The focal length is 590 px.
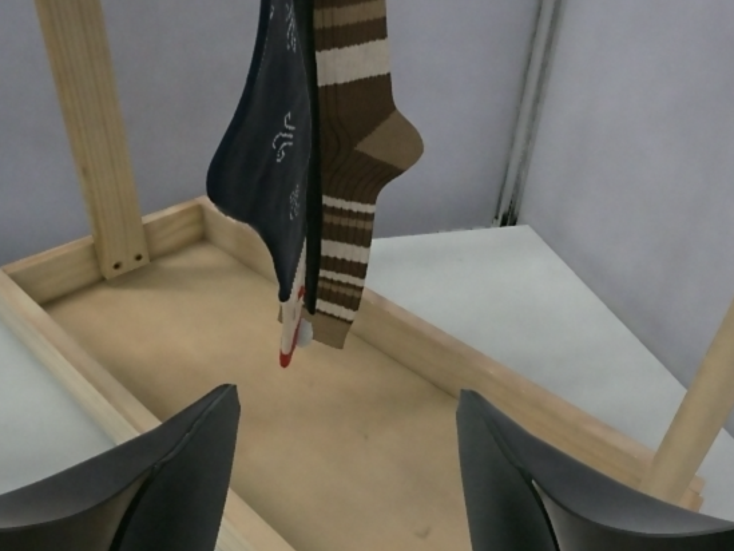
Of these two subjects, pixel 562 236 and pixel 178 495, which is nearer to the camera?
pixel 178 495

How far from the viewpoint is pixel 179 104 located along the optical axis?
25.85 inches

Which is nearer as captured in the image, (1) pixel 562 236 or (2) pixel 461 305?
(2) pixel 461 305

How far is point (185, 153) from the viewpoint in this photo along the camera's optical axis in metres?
0.69

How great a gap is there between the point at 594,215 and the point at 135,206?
1.645 ft

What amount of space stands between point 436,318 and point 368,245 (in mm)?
197

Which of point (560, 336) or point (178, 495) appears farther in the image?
point (560, 336)

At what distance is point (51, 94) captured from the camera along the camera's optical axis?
61.5cm

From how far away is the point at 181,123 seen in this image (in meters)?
0.67

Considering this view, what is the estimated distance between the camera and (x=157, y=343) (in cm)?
55.2

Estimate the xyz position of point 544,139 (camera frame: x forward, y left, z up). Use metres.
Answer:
(0.757, -0.230, 0.175)

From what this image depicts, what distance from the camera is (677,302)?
57.3 cm

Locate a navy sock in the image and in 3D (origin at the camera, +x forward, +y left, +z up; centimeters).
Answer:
(261, 123), at (24.6, 4.4, 6.3)

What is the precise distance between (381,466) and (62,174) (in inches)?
18.99

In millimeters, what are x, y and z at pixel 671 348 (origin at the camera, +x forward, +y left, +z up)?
(586, -306, -73)

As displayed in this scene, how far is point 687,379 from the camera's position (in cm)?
57.1

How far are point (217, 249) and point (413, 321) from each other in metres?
0.28

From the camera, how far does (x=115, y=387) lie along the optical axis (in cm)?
44.0
